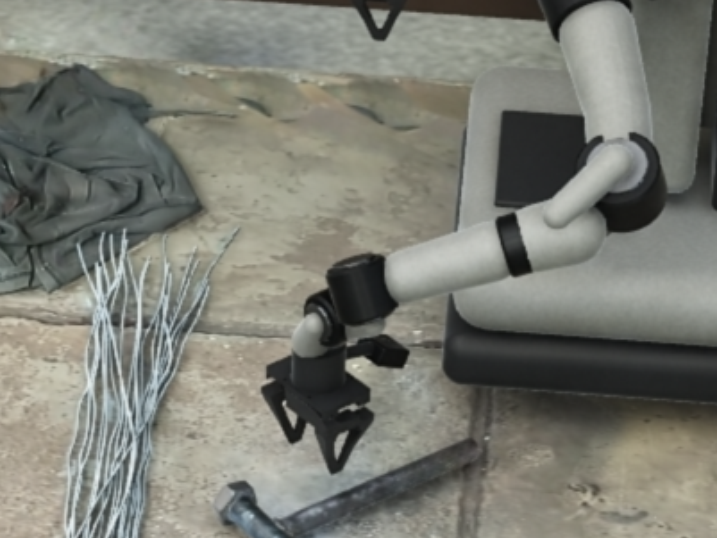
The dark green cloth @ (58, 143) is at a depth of 4.96 m.
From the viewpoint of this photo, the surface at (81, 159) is 4.93 m away.
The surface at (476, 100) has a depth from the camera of 4.72 m.
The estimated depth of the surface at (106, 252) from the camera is 4.75 m.
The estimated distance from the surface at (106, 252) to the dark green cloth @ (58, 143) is 0.26 m.
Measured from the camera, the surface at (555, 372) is 4.44 m away.
